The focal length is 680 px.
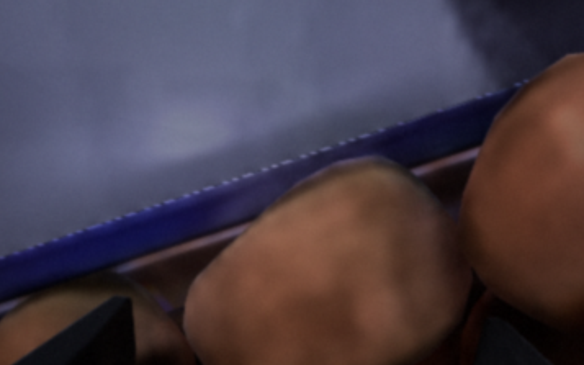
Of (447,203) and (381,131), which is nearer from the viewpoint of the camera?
(381,131)

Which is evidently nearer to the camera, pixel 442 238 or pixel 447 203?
pixel 442 238

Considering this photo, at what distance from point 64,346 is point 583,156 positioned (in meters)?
0.075

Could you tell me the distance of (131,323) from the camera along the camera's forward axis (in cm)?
11.5

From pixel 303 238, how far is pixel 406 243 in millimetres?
16

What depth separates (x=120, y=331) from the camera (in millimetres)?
109

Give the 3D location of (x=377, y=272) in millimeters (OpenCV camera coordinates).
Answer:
(13, 14, 106)

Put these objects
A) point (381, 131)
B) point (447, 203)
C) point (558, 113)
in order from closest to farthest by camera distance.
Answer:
point (558, 113)
point (381, 131)
point (447, 203)

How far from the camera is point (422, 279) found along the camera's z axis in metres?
0.106

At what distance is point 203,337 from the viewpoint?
0.119 m

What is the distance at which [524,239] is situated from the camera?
98 mm

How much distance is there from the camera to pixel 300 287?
110 mm

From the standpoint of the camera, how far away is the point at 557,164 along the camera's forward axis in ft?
0.310

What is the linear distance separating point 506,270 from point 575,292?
0.034 ft

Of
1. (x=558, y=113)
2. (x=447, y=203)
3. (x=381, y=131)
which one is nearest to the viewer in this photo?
(x=558, y=113)

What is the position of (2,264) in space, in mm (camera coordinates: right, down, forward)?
(-54, 15, 130)

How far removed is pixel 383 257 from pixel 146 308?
51 millimetres

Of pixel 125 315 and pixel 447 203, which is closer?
pixel 125 315

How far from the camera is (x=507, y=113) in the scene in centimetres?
10.3

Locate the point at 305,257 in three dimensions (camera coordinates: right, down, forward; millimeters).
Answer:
(2, 12, 109)

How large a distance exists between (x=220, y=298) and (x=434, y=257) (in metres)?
0.037

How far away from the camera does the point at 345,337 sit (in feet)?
0.359
